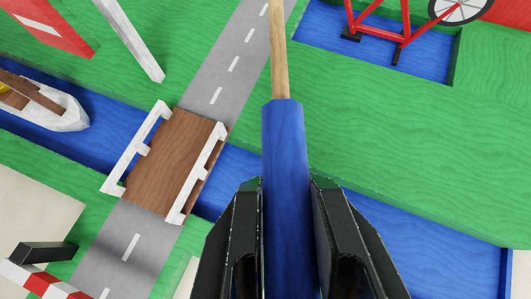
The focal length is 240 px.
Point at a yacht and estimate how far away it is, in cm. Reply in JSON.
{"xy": [58, 106], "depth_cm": 22.1}
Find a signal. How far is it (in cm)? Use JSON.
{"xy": [64, 32], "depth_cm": 12.7}
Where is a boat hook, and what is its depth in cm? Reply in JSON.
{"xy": [283, 197], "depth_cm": 8.3}
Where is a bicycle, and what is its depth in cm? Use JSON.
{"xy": [446, 14], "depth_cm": 20.6}
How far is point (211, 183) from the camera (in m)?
0.22
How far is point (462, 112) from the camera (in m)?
0.21
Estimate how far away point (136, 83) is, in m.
0.23
